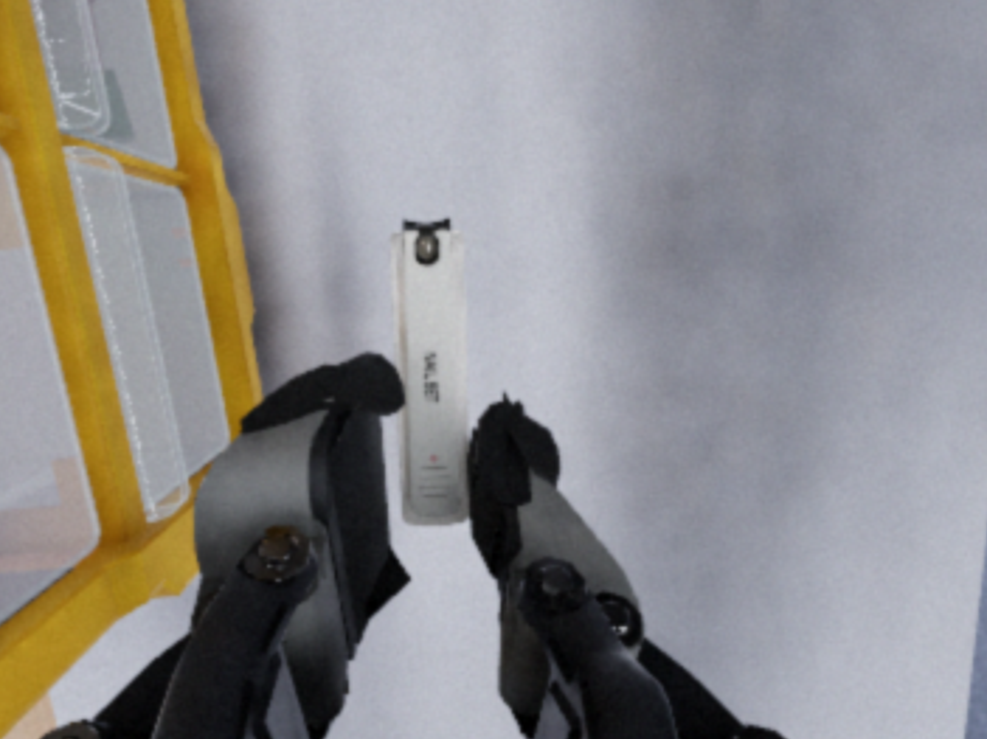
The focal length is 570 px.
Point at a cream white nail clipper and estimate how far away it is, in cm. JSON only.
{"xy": [434, 448], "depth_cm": 12.4}
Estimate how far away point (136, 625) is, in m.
0.315
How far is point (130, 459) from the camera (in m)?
0.177
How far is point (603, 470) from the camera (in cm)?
28.4
